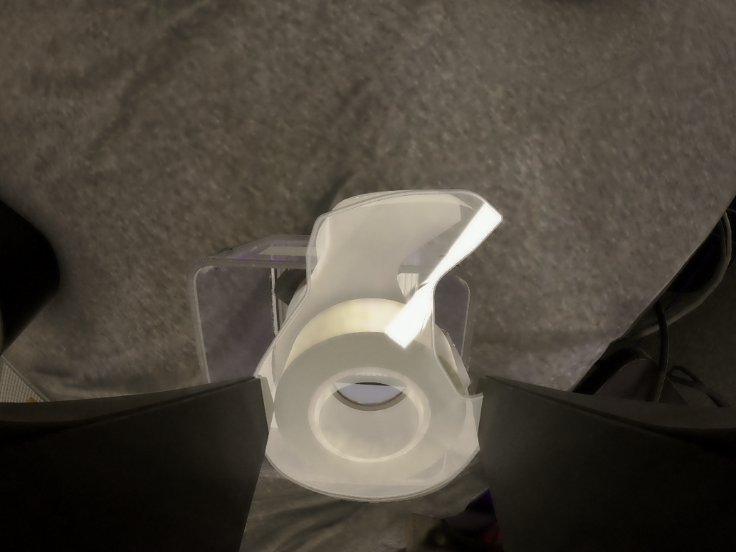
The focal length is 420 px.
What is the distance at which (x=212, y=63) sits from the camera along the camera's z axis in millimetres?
184

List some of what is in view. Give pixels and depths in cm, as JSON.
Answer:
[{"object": "black tape dispenser", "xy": [24, 265], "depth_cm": 18.8}, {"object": "clear tape roll", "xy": [379, 244], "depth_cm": 7.8}]

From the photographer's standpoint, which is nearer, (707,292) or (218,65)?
(218,65)

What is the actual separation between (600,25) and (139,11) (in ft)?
0.802

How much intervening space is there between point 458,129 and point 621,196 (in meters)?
0.100

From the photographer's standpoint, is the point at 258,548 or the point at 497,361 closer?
the point at 497,361

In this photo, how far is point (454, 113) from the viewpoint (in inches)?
7.51

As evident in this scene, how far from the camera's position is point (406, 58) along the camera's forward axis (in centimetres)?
17.7

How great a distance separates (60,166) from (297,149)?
15.1 centimetres

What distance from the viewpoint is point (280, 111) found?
0.192 meters

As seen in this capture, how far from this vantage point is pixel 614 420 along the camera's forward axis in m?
0.038

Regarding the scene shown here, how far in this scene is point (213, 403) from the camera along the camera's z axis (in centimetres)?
6.3

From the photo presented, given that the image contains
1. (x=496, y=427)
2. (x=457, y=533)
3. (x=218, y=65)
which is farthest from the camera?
(x=457, y=533)

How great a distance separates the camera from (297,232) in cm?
20.8

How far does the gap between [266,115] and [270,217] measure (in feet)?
0.169

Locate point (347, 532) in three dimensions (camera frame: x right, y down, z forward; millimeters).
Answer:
(-17, 190, 275)

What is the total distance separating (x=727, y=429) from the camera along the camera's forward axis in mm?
22

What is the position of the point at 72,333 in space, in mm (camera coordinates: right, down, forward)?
(-203, 41, 241)
